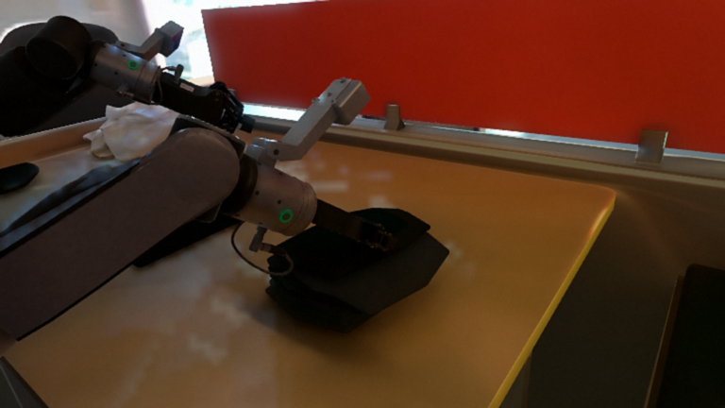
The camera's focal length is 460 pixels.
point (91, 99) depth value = 2.004 meters
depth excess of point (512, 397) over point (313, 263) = 0.592 meters
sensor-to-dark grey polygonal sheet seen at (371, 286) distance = 0.537 meters
